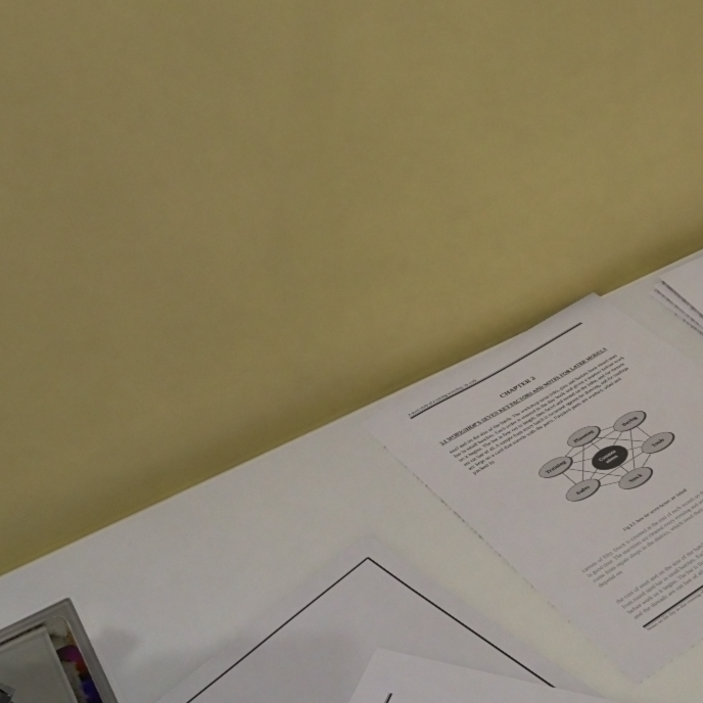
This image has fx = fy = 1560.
**Depth reading at the spot at pixel (x=512, y=619)?**
94.7 cm.

**How far is the spot at pixel (x=141, y=535) from where the picture was taken?**
106.4 cm.

**Let me know the depth of the spot at pixel (x=240, y=505).**
106.8 cm.

**Checking: how far is the spot at pixel (x=352, y=574) from my camera right now?**
99.7 cm.

**Checking: how far is the spot at pixel (x=300, y=506) from my camera right now?**
105.6 cm.

**The spot at pixel (x=141, y=535) and the spot at pixel (x=300, y=506): distance?**
10.9 cm.

